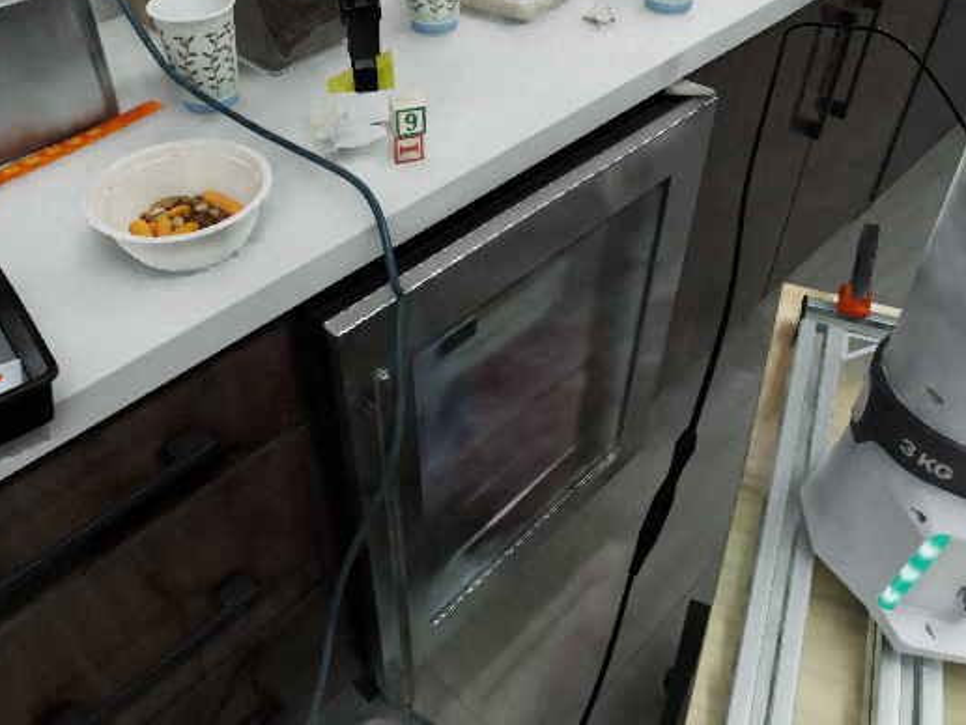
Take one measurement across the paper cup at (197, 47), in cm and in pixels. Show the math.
True size: about 7.1 cm
Edge pixels: (164, 49), (235, 46)
Apparent size = sqrt((235 - 164)^2 + (49 - 46)^2) = 71 px
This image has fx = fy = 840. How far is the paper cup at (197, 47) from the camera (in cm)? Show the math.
Distance = focal length * true size / apparent size = 840 * 7.1 / 71 = 84.0 cm
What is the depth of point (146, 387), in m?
0.651
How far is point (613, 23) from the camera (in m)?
1.074
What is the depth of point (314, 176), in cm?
81.4
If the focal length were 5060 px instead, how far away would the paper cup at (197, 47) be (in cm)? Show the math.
Distance = focal length * true size / apparent size = 5060 * 7.1 / 71 = 506.0 cm
